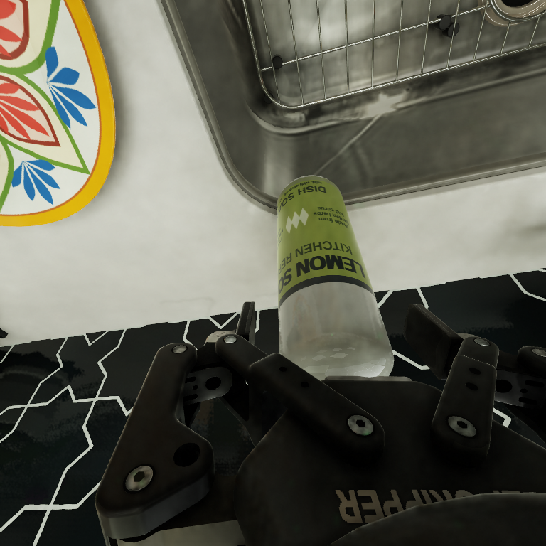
To grab the sink grid rack at pixel x=449, y=27, do I steer left or right?
right
State whether the surface at x=217, y=316 appears left or right of the gripper.
left
Horizontal and vertical move so the jaws point at the surface at x=522, y=313 (millimetres)? Number only. Count right and up as positive.
(240, -62)
If I wanted my jaws lined up with the surface at x=48, y=485, how far would I slide sideways (millimetres)? Number only. Use signs: + is right.
-273
